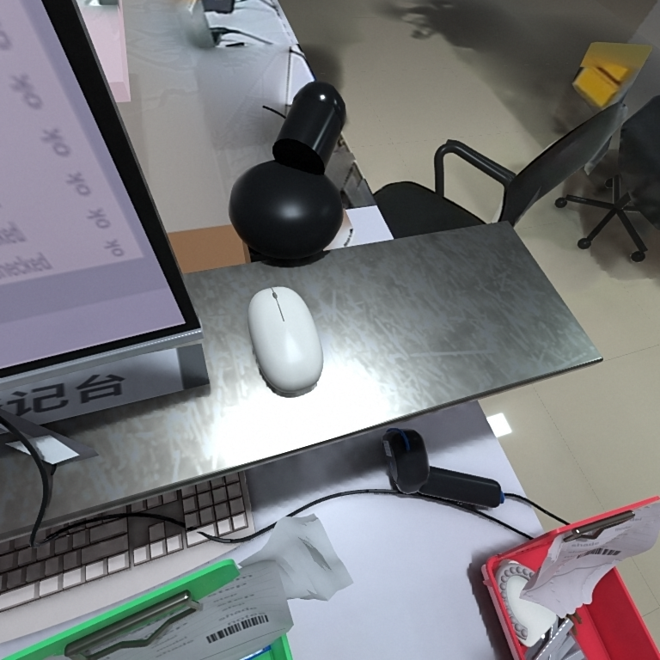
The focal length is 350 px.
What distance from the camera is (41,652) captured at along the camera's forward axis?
0.618 feet

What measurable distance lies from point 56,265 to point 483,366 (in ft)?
1.097

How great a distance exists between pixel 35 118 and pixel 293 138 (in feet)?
0.834

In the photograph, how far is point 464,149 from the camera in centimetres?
122.7

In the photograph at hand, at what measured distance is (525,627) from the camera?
1.380 ft

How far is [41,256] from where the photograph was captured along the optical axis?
15.3 cm

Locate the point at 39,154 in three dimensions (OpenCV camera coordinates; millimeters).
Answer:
(-104, -63, 125)

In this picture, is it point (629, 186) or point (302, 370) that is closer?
point (302, 370)

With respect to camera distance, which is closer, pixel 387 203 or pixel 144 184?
pixel 144 184

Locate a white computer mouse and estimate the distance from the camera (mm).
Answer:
[274,330], 298 mm

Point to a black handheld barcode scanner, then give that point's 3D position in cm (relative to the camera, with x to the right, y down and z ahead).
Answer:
(410, 457), at (10.5, 16.7, 46.0)

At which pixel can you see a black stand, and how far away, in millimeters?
(278, 214), 335 millimeters

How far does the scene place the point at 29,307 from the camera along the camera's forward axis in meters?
0.169

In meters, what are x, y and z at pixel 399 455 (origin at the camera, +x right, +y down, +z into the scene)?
(0.091, 0.166, 0.463)

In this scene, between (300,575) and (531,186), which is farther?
(531,186)

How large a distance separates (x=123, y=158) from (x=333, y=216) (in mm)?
242

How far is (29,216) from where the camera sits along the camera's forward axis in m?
0.139

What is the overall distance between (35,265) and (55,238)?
0.018 m

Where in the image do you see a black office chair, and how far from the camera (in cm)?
(406, 211), 126.1 cm

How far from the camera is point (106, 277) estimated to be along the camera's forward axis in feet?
0.563

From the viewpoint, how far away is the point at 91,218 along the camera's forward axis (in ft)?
0.486
